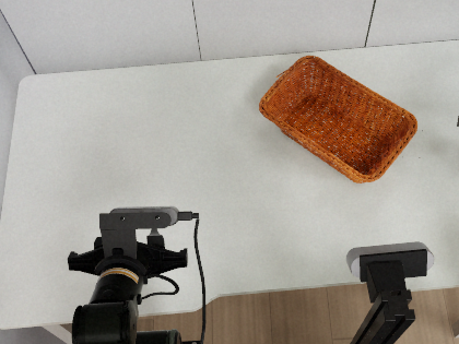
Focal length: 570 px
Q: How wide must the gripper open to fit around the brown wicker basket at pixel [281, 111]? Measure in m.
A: 0.18 m
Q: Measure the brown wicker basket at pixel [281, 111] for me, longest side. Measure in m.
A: 0.31 m
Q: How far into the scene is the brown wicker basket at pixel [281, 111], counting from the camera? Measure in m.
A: 1.26 m
